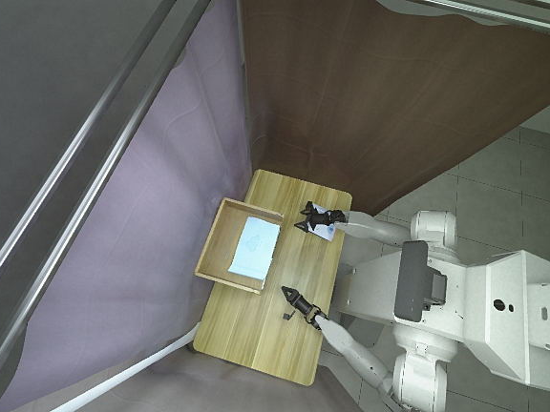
**Depth reading at the light blue album at (252, 236)?**
1.09 m

**Say how far the point at (69, 231) is from the light blue album at (252, 236).**
0.77 m

**Which is farther from the spot the photo was taken from, the point at (456, 10) or the point at (461, 213)?**
The point at (461, 213)

**Please identify which of the point at (230, 326) and the point at (452, 187) is nearest the camera.**
The point at (230, 326)

**For this image, determine the depth of the point at (69, 231).**
0.35 m

**Is the camera more than 0.6 m away from the point at (329, 247)?**
Yes

**Please give distance of the point at (461, 213) from the point at (402, 213).**
0.55 m

**Estimate the camera's range to the point at (402, 213).**
2.30 m

